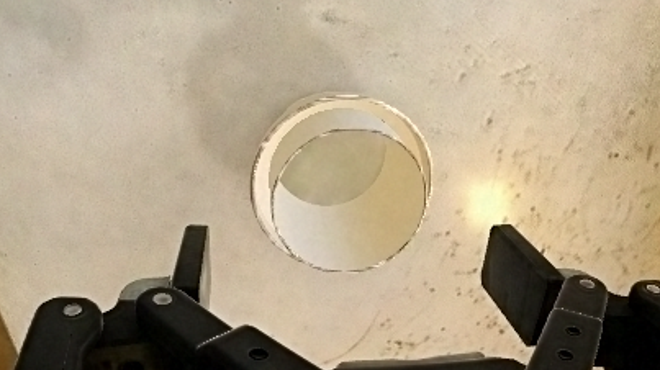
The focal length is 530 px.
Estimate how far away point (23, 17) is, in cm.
22.7
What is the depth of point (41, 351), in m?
0.085
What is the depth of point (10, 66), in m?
0.233
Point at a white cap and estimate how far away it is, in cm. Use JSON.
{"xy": [338, 146], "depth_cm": 24.9}
